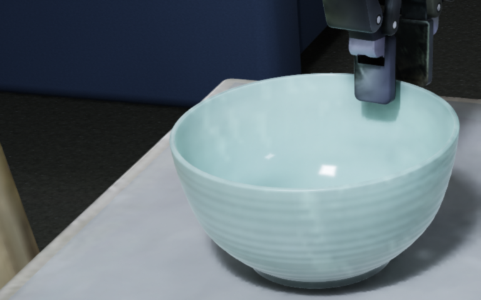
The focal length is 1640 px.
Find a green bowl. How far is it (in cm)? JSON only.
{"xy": [258, 158], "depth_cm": 91.3}
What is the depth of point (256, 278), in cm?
86.0
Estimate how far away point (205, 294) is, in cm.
84.8
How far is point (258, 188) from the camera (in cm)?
78.5
